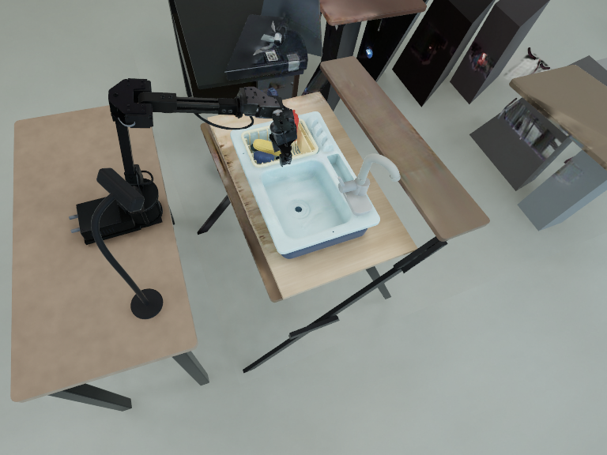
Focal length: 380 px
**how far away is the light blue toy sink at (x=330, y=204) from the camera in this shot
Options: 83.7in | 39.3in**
39.3in

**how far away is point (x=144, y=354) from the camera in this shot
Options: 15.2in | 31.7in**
31.7in

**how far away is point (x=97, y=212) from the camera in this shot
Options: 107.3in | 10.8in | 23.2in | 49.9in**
23.2in

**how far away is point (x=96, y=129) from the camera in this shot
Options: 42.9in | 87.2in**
42.9in

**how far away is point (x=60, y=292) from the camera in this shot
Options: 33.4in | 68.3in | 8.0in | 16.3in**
33.4in

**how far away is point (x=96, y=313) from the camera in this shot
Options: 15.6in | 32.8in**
32.8in

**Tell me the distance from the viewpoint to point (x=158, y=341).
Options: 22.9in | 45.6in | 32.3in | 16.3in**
32.3in

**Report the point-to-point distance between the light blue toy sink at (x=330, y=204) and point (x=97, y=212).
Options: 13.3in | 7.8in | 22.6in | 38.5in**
22.6in

